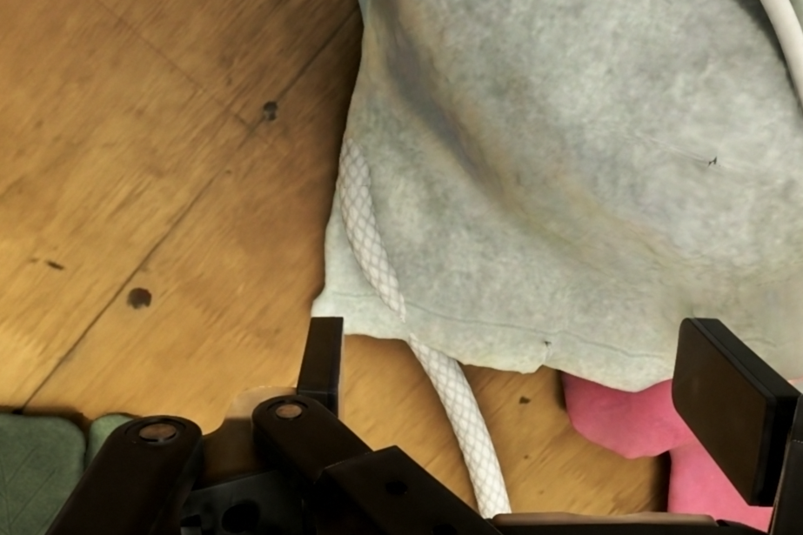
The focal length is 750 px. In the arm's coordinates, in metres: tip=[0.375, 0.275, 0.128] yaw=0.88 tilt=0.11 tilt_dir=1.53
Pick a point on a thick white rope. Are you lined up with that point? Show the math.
Thick white rope: pixel (483, 471)
Spot straight below the gripper: (423, 220)
Error right in the picture ≈ 0.027 m
Error up in the picture ≈ -0.108 m
Picture right, in the arm's axes = (cos(yaw), sin(yaw)) = (cos(0.88), sin(0.88)) = (0.637, 0.771)
Picture up, in the arm's axes = (-sin(yaw), cos(yaw)) = (-0.771, 0.637)
Move = error right * picture right + error up * picture up = 0.027 * (0.637, 0.771) + (-0.108) * (-0.771, 0.637) = (0.100, -0.048) m
New position = tip + move = (0.375, 0.275) + (0.100, -0.048) = (0.475, 0.227) m
Length of the move = sqrt(0.100^2 + (-0.048)^2) = 0.111 m
Lined up (within 0.02 m)? 0.111 >= 0.02, so no
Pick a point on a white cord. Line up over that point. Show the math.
White cord: pixel (788, 28)
Spot straight below the gripper: (423, 220)
Error right in the picture ≈ 0.079 m
Error up in the picture ≈ 0.069 m
Picture right, in the arm's axes = (cos(yaw), sin(yaw)) = (cos(0.88), sin(0.88)) = (0.637, 0.771)
Picture up, in the arm's axes = (-sin(yaw), cos(yaw)) = (-0.771, 0.637)
Move = error right * picture right + error up * picture up = 0.079 * (0.637, 0.771) + 0.069 * (-0.771, 0.637) = (-0.003, 0.105) m
New position = tip + move = (0.375, 0.275) + (-0.003, 0.105) = (0.372, 0.380) m
Length of the move = sqrt((-0.003)^2 + 0.105^2) = 0.105 m
Lined up already (within 0.02 m)? 0.105 >= 0.02, so no
